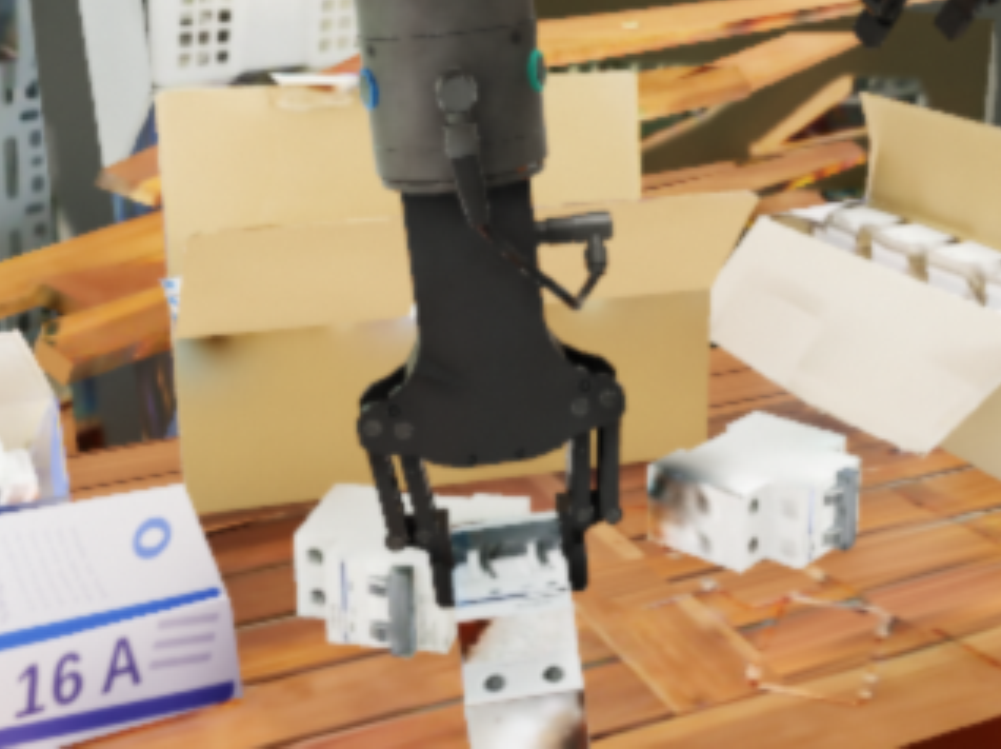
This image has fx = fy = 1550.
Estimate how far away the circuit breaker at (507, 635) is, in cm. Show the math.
True size ~ 3.9 cm
Opposite edges: (458, 641), (574, 629)
Size in the image = sqrt((574 - 458)**2 + (641 - 629)**2) = 117 px
Depth = focal length * true size / size in the image = 1550 * 3.9 / 117 = 51.7 cm
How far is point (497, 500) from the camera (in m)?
0.694
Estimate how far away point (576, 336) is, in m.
0.803
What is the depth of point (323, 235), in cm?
68.9
